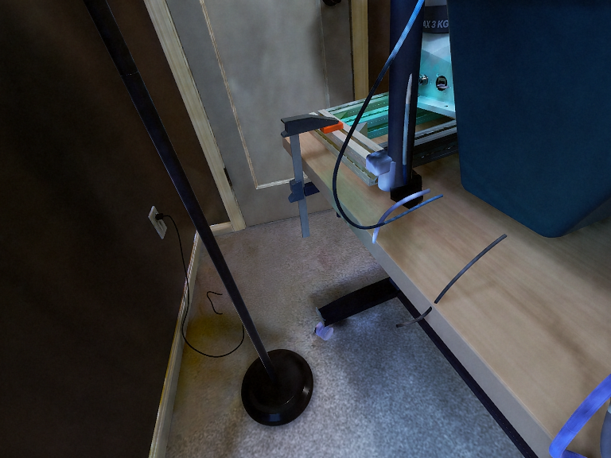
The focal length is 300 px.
Find the distance between the black floor lamp located at 286,389 and the camera.
Answer: 0.86 meters
What depth does the camera see the blue cord located at 558,449 at?
Answer: 0.15 meters
The blue cord located at 558,449 to the black floor lamp located at 286,389, how far?
Answer: 0.82 meters
Can you tell me whether the black cord located at 356,123 or the spot at 326,157 is closer to the camera?
Answer: the black cord located at 356,123
How far back from the lens is the spot at 438,383?
Answer: 0.85 meters
Which is farther away in this picture, the spot at 572,304 or the spot at 138,352?
Answer: the spot at 138,352
Camera-wise, the spot at 442,316 or the spot at 224,205, which is closer?
Answer: the spot at 442,316
Please estimate how far the spot at 438,383 lies from the black cord located at 356,123.
Answer: 0.88 meters
